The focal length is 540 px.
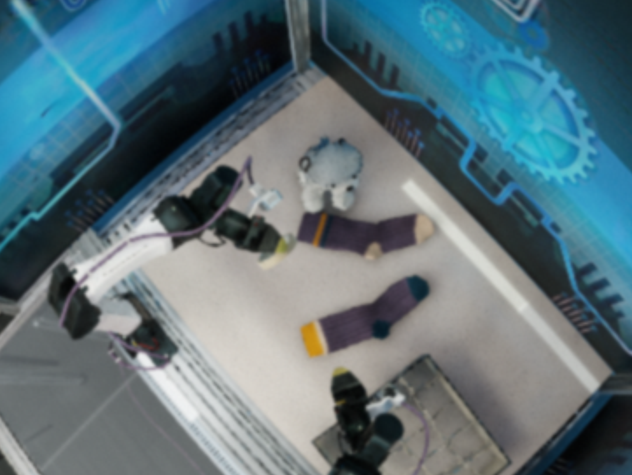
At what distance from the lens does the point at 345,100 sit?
1420mm

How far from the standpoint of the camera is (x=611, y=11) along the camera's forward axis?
55.5cm

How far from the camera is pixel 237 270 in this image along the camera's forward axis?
131.2 centimetres

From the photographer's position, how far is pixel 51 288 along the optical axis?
34.62 inches

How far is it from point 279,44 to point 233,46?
0.168 metres

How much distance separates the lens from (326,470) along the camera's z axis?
117.6 centimetres

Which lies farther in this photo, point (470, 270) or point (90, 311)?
point (470, 270)

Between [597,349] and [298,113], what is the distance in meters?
0.985

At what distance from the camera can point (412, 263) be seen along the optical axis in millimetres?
1295

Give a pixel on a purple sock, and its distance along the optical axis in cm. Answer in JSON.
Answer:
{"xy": [393, 300], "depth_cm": 126.0}

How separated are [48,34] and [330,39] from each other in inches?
26.85

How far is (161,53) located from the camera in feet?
3.544

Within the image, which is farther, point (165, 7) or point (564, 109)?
point (165, 7)

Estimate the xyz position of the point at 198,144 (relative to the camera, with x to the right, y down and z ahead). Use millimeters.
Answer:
(-326, -258, 1469)

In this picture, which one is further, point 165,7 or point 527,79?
point 165,7

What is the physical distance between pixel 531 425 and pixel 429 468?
0.272m

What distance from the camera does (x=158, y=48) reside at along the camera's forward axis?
3.475 ft

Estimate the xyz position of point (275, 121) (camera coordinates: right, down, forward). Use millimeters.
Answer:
(-109, -305, 1413)
